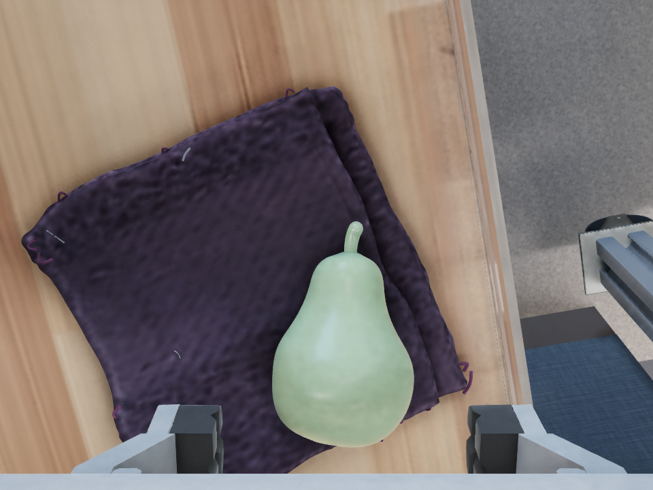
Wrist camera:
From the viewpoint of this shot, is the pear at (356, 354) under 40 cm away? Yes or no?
Yes
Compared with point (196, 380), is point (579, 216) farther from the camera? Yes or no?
Yes
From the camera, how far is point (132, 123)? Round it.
26 cm
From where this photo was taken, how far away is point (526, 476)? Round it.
16 cm
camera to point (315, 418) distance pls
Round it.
22 cm
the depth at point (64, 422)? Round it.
28 cm
